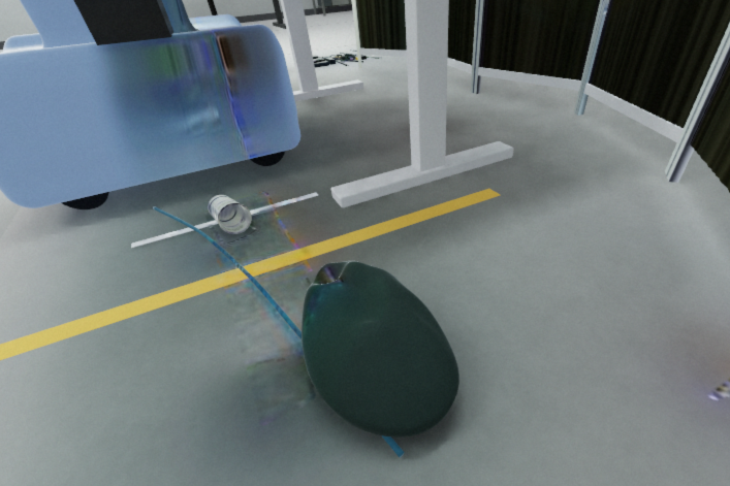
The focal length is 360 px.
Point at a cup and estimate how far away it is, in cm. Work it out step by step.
Location: (233, 221)
Endpoints: (208, 204), (248, 226)
Span in the image = √((248 - 208)² + (226 - 204)²) = 46 px
Physical span ≈ 10.3 cm
Distance = focal length × physical span / span in the image = 360 × 10.3 / 46 = 80.6 cm
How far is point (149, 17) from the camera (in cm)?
73.8
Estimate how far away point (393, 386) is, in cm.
40.6
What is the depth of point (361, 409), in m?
0.41
